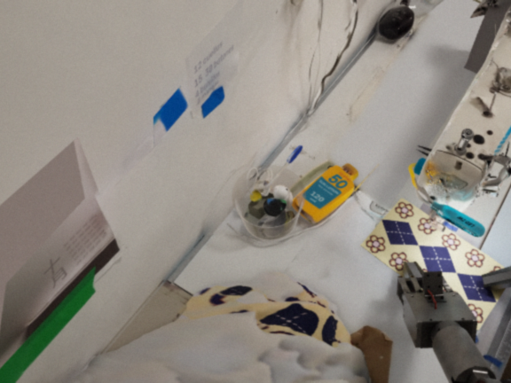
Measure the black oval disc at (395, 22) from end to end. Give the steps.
Physical size ≈ 8.8 cm
Edges: (382, 37), (410, 8)
Size in pixels = sqrt((410 - 382)^2 + (37 - 8)^2) = 40 px
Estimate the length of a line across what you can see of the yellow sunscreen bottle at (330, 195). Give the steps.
Physical size ≈ 6.5 cm
Edges: (316, 178), (339, 205)
Size in pixels = sqrt((339 - 316)^2 + (205 - 178)^2) = 35 px
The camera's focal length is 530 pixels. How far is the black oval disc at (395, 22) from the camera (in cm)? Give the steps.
Depth = focal length * physical size / size in pixels = 530 * 8.8 / 40 = 116.6 cm
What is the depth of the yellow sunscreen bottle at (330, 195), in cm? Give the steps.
Depth = focal length * physical size / size in pixels = 530 * 6.5 / 35 = 98.4 cm
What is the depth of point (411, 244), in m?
0.930
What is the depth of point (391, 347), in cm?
83.6
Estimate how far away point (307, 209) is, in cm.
93.6
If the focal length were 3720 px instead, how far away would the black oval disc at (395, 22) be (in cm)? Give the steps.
Depth = focal length * physical size / size in pixels = 3720 * 8.8 / 40 = 818.4 cm
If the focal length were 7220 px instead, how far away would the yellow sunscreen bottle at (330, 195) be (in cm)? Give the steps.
Depth = focal length * physical size / size in pixels = 7220 * 6.5 / 35 = 1340.9 cm
